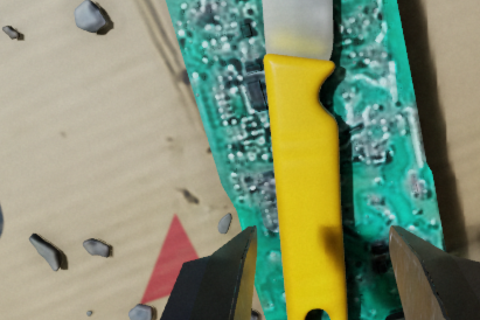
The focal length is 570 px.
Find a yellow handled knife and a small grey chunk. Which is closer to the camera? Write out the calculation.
Yellow handled knife: pixel (300, 26), depth ~ 17.2 cm
Small grey chunk: pixel (92, 14), depth ~ 20.1 cm
Comparison: 17.2 < 20.1
Closer: yellow handled knife
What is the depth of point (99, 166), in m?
0.220
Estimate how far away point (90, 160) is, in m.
0.219
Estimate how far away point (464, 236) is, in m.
0.230
